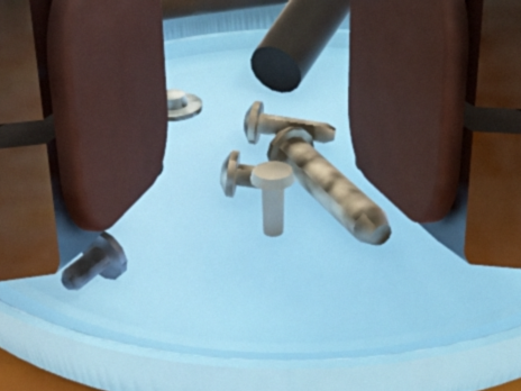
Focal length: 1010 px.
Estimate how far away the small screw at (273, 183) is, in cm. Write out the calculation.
Physical span ≈ 1.0 cm
Edges: (268, 161), (284, 225)
Span in pixels = sqrt((284 - 268)^2 + (225 - 161)^2) = 66 px
Depth = focal length * physical span / span in pixels = 1010 * 1.0 / 66 = 15.3 cm
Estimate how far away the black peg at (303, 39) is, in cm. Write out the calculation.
Physical span ≈ 1.1 cm
Edges: (275, 20), (321, 52)
Span in pixels = sqrt((321 - 275)^2 + (52 - 20)^2) = 56 px
Depth = focal length * physical span / span in pixels = 1010 * 1.1 / 56 = 19.8 cm
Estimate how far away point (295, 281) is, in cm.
14.5
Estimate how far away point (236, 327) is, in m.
0.137
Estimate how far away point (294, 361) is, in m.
0.120
